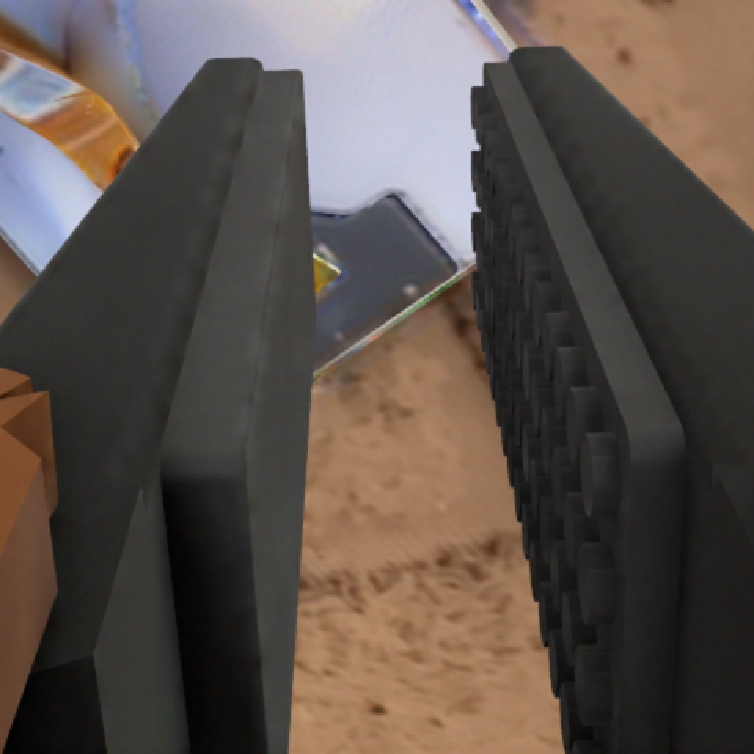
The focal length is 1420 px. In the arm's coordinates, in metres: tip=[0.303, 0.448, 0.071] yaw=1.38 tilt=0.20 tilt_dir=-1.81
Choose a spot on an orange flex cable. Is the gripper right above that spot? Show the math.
Orange flex cable: at (95, 142)
Where the gripper would land: (510, 7)
Error right in the picture ≈ -0.057 m
Error up in the picture ≈ -0.017 m
Picture right, in the arm's axes = (cos(yaw), sin(yaw)) = (cos(1.38), sin(1.38)) = (0.190, 0.982)
Picture up, in the arm's axes = (-sin(yaw), cos(yaw)) = (-0.982, 0.190)
Move = error right · picture right + error up · picture up = -0.057 · (0.190, 0.982) + (-0.017) · (-0.982, 0.190) = (0.006, -0.059) m
New position = tip + move = (0.303, 0.448) + (0.006, -0.059) = (0.309, 0.389) m
Distance to move = √(0.006² + (-0.059)²) = 0.059 m
Lined up (within 0.02 m)? 0.059 ≥ 0.02, so no
